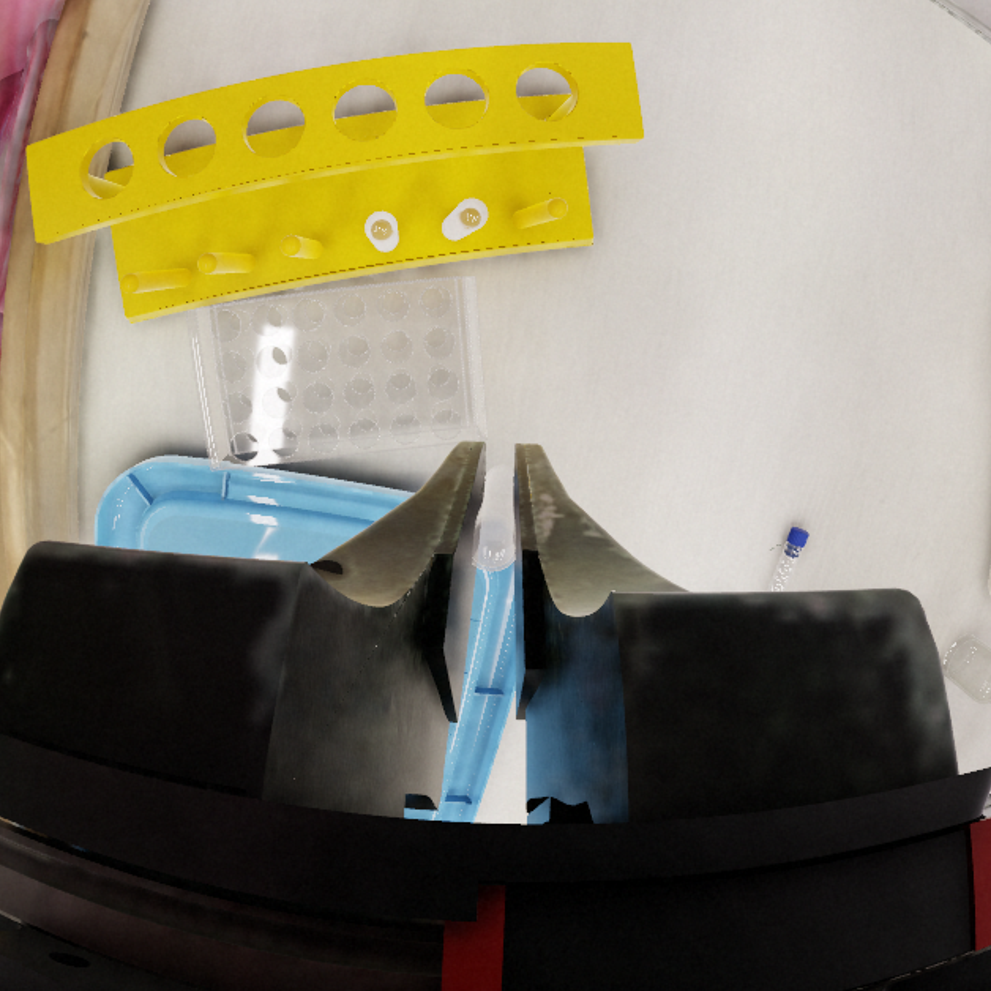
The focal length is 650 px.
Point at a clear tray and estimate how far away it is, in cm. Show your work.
Location: (220, 388)
Endpoints: (330, 289), (348, 455)
Span in the image = sqrt((348 - 330)**2 + (455 - 289)**2) = 167 px
Actual span ~ 7.5 cm
Distance from the camera = focal length * actual span / span in the image = 650 * 7.5 / 167 = 29.2 cm
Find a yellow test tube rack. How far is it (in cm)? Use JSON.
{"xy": [412, 168], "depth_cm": 27.7}
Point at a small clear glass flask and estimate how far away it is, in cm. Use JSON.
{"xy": [985, 679], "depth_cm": 39.9}
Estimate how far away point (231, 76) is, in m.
0.263
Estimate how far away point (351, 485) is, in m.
0.309
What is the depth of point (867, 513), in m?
0.390
